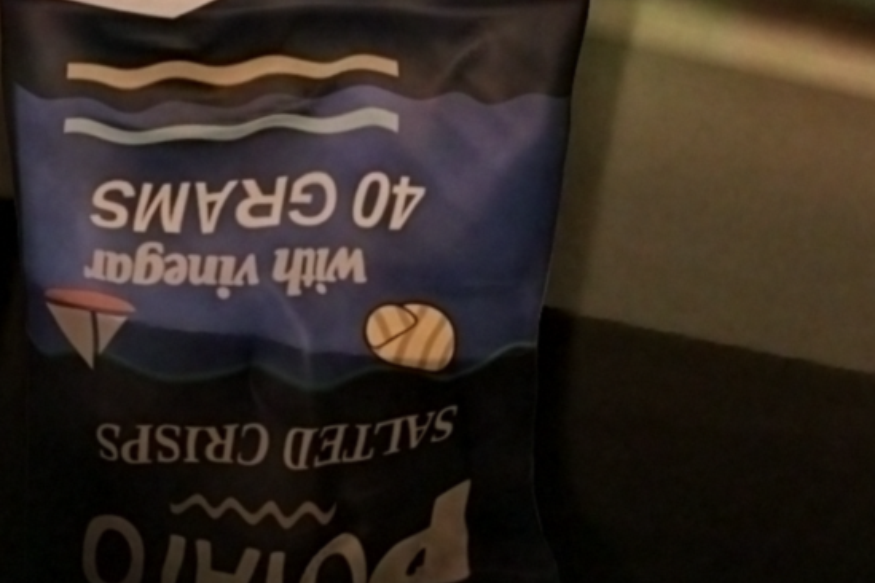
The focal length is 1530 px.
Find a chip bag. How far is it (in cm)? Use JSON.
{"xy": [225, 306], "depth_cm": 35.9}
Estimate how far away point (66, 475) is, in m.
0.38
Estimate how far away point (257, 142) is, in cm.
35.4
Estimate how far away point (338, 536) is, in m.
0.38
